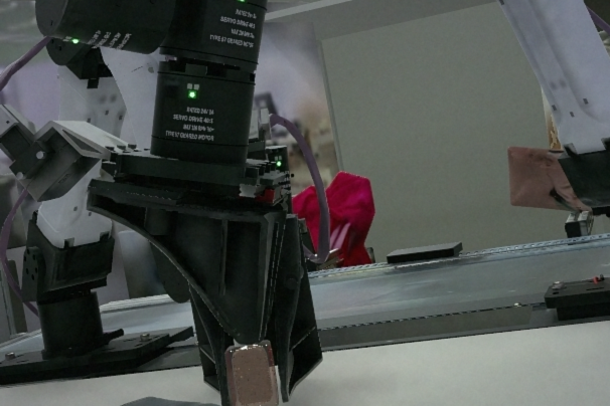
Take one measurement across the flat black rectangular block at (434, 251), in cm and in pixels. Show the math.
Physical span ≈ 11.2 cm
Endpoints: (386, 257), (462, 248)
Span in the image = √((462 − 386)² + (257 − 248)²) = 77 px
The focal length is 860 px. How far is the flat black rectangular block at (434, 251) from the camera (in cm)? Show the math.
Distance = focal length × physical span ÷ span in the image = 860 × 11.2 ÷ 77 = 125.1 cm
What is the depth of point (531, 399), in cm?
54.5
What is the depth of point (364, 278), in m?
1.238
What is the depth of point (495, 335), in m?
0.739
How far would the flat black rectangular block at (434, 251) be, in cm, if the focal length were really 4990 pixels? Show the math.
Distance = focal length × physical span ÷ span in the image = 4990 × 11.2 ÷ 77 = 725.8 cm
